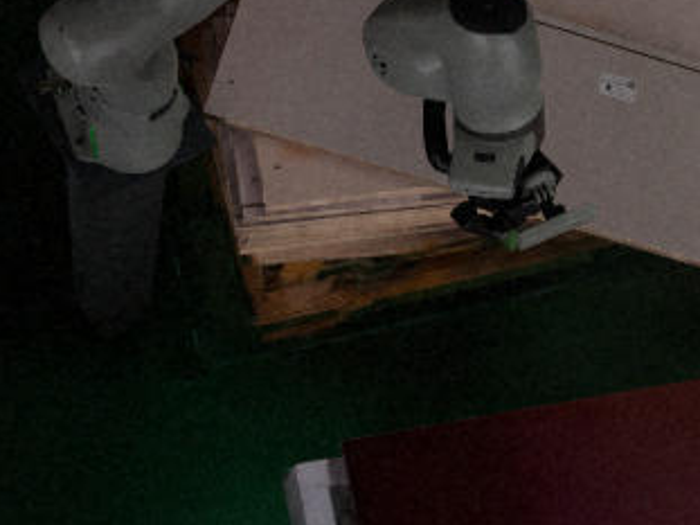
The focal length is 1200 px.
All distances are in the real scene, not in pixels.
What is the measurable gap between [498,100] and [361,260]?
1225 millimetres

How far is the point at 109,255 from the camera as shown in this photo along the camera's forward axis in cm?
211.2

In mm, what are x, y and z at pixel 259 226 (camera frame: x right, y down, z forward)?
(-138, -55, 1842)

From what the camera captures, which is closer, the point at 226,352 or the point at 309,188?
the point at 309,188

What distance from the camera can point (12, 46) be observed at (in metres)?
2.780

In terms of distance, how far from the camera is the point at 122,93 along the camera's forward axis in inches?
59.42

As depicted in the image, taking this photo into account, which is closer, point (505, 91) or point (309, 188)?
point (505, 91)

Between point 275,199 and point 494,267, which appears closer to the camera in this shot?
point 275,199

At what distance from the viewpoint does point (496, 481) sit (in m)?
1.732

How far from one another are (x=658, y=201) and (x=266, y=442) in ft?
3.495

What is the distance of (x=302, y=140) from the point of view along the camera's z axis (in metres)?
1.800

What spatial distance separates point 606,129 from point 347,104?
413mm

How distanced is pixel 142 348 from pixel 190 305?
17.4 cm

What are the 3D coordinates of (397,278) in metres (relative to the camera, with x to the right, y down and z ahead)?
(0.093, 0.031, 2.392)

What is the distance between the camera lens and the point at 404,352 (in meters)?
2.700

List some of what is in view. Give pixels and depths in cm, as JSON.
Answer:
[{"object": "pallet", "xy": [424, 271], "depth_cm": 240.8}]

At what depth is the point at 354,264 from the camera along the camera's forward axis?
234.2 cm

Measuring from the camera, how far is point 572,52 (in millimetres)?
1945
